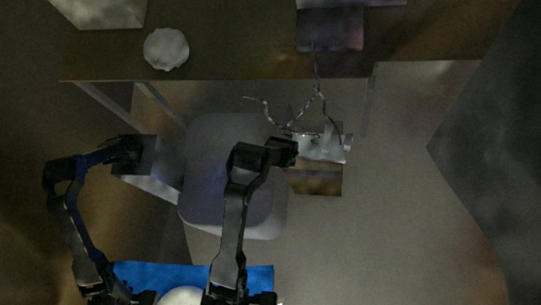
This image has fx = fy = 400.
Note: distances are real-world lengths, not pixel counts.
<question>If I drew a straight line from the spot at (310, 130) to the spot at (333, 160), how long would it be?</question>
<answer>Around 0.5 ft</answer>
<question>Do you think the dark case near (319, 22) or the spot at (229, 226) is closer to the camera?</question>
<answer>The spot at (229, 226)</answer>
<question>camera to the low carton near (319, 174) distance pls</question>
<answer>Around 5.0 ft</answer>
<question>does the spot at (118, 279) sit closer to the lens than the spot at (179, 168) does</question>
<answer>Yep</answer>
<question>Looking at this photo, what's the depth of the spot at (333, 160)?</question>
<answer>Around 4.8 ft</answer>
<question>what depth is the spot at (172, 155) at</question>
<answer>Around 4.7 ft</answer>
